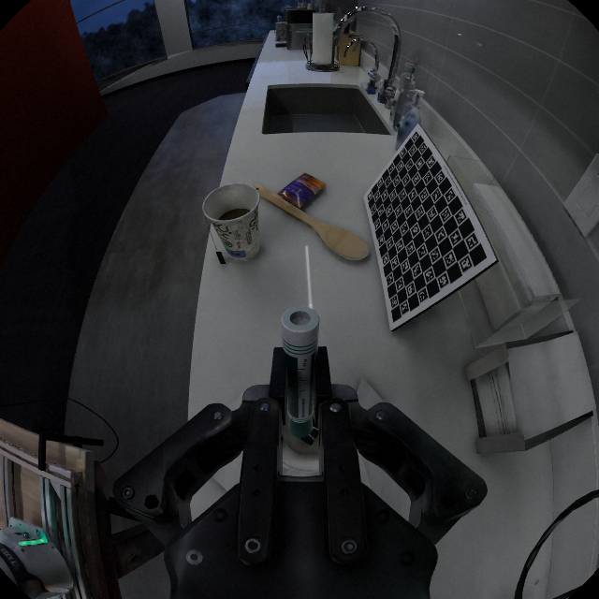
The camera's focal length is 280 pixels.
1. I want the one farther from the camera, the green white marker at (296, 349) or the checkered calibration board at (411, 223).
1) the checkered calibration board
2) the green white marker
1) the checkered calibration board
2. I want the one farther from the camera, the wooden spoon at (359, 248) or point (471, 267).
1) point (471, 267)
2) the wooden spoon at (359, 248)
2) the wooden spoon at (359, 248)
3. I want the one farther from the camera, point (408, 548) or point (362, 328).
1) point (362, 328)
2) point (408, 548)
1) point (362, 328)
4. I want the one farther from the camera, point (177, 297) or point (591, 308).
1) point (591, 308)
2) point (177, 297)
2) point (177, 297)
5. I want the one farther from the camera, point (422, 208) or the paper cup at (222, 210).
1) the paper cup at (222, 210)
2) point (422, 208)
1) the paper cup at (222, 210)
